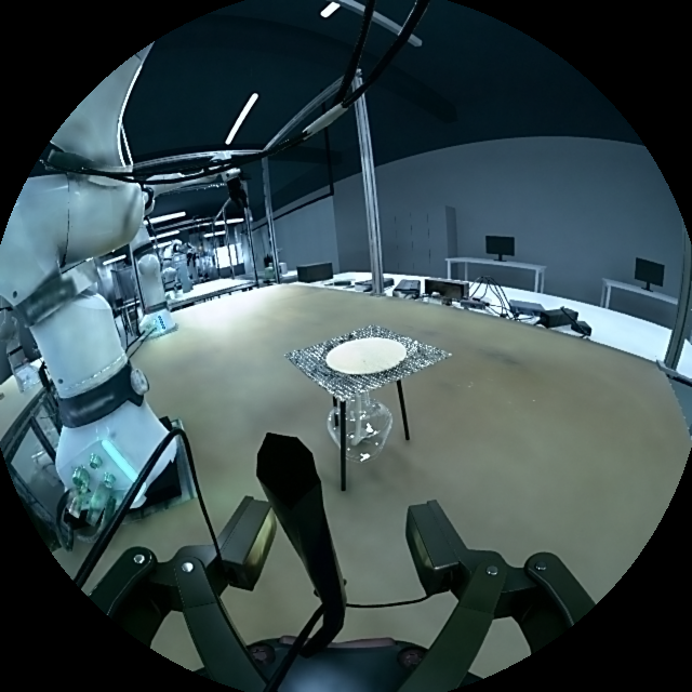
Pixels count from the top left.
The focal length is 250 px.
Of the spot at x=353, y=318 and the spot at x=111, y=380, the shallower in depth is the spot at x=111, y=380.
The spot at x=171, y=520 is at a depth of 185 mm.
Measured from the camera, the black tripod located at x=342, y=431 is 221 mm away.
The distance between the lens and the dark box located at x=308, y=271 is 1900 mm.
